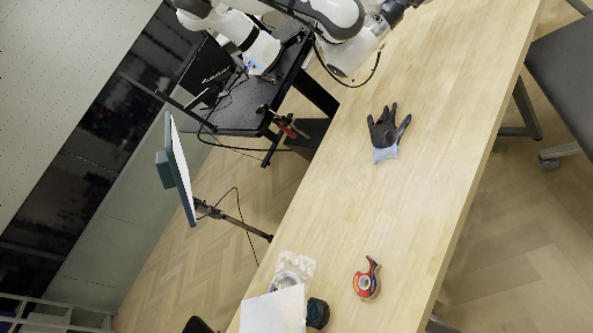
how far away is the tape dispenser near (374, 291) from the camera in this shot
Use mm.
Approx. 568 mm
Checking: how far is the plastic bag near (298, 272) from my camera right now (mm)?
Approx. 751 mm
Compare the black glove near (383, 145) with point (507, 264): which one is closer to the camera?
The black glove near (383, 145)
